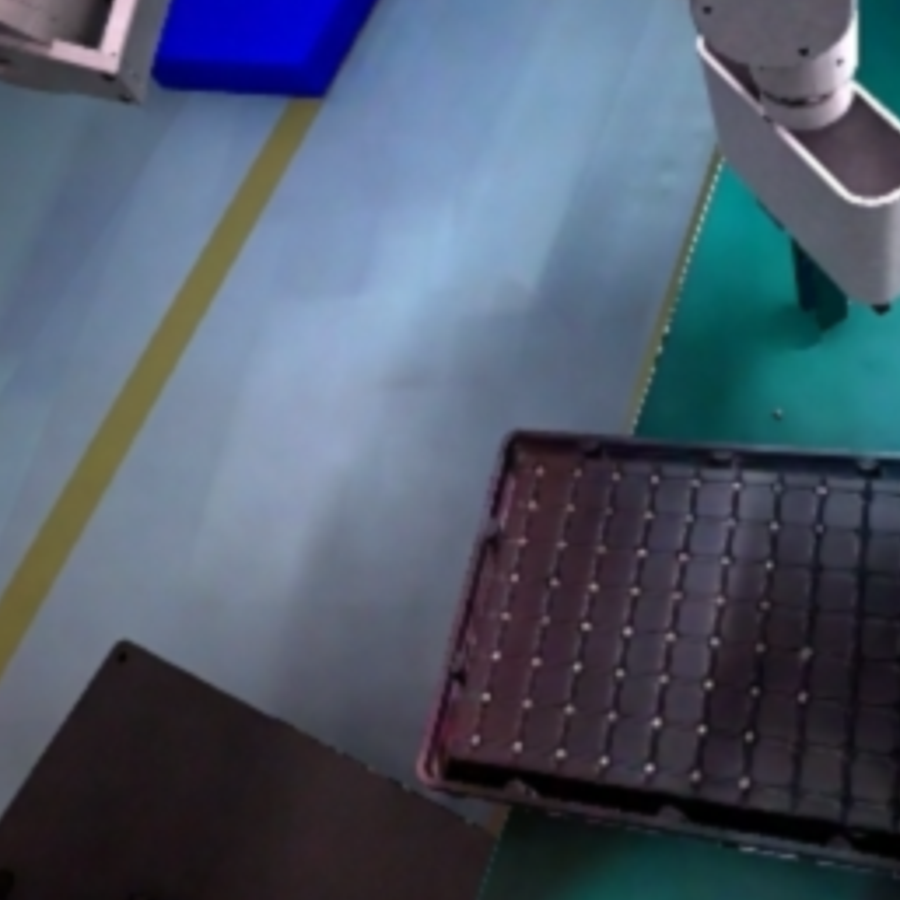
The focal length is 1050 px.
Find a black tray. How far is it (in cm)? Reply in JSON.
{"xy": [866, 782], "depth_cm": 51.9}
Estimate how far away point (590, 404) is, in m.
1.55
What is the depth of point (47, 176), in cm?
213.3
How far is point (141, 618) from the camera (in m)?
1.54
